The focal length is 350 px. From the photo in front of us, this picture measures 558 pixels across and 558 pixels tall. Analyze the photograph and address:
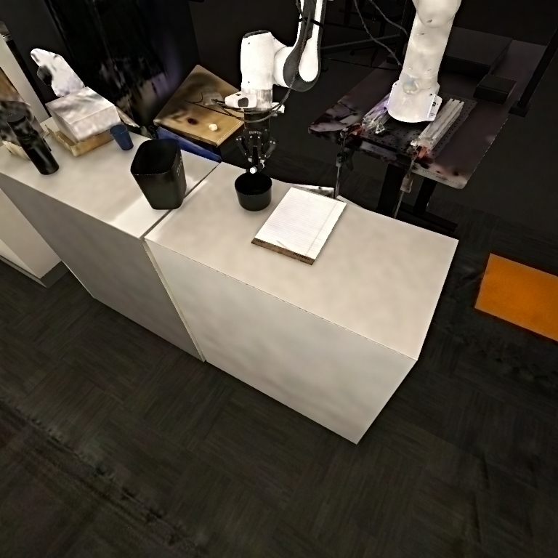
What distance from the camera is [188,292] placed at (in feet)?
4.416

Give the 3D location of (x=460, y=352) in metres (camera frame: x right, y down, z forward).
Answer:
(1.036, 0.422, 2.004)

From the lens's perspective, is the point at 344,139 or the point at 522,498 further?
the point at 522,498

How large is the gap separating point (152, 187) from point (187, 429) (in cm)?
126.6

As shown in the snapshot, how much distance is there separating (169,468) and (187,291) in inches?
38.07

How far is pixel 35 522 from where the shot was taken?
160.0 centimetres

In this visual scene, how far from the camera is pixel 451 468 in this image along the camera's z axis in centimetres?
166.8

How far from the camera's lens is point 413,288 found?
3.344 feet

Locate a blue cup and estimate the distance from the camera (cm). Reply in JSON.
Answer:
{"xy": [122, 131], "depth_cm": 146.1}

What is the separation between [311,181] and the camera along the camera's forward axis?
2932mm

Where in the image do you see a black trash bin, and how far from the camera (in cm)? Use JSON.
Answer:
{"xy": [154, 155], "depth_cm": 125.2}

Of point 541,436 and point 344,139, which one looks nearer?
point 344,139

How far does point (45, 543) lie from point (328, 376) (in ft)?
4.894

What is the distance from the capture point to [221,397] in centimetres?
190.4

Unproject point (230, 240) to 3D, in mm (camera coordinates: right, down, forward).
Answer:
(-159, -128, 1153)

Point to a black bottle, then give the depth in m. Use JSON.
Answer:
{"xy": [20, 130], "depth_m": 1.243}

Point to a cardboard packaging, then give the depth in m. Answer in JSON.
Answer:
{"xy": [73, 148], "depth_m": 1.422}

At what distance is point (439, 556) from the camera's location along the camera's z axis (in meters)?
1.479

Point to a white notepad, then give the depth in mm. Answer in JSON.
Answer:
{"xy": [298, 222], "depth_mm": 1181}

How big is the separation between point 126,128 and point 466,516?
2.224 metres

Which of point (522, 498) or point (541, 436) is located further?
point (541, 436)

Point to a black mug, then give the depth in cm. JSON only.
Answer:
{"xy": [258, 190], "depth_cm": 127.8}

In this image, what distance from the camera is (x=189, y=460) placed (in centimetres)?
172.8
